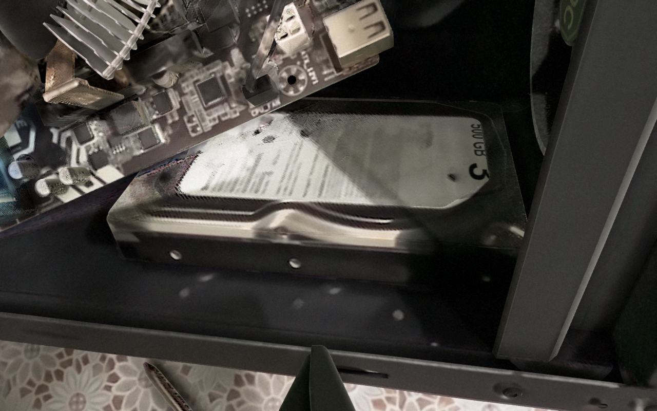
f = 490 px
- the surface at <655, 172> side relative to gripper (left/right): Right.
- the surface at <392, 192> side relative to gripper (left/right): Right.
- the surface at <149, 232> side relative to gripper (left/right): Left.
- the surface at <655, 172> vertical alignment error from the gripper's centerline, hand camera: Up: 4.1 centimeters.
